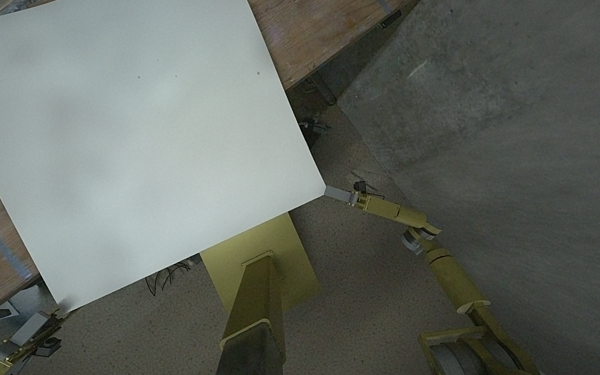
Query: What's the depth of pixel <226, 186> in this frame?
Result: 46.2 cm
Query: The long off-white slab at <68, 93> vs pixel <433, 308>: is the first one nearer the camera?
Result: Yes
Query: How far from the camera would you say pixel <352, 355> is?
Result: 142.6 cm
Query: For pixel <479, 158> and pixel <559, 23>, how much farther from the camera is the first?
Result: 36.7 cm
Query: Report the depth value at pixel <537, 167>.
Result: 67.4 cm
